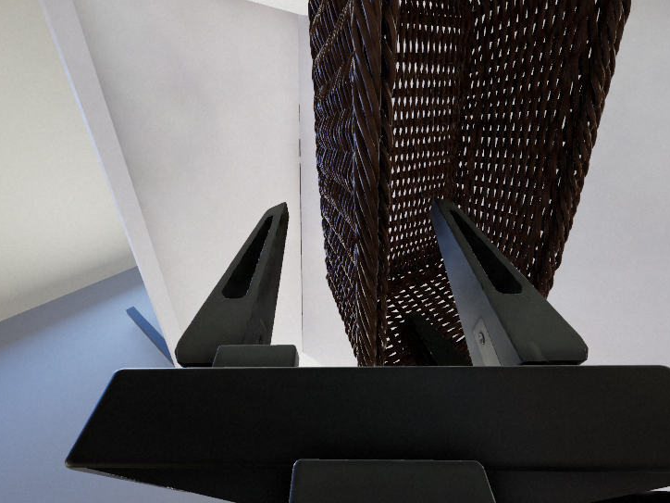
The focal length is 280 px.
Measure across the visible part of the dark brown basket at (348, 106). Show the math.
Actual size: about 19.4 cm
Edges: (316, 168), (588, 168)
Size in the image = 588 - 316 = 272 px
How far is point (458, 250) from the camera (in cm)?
9.7
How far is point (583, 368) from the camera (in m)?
0.051
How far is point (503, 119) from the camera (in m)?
0.229
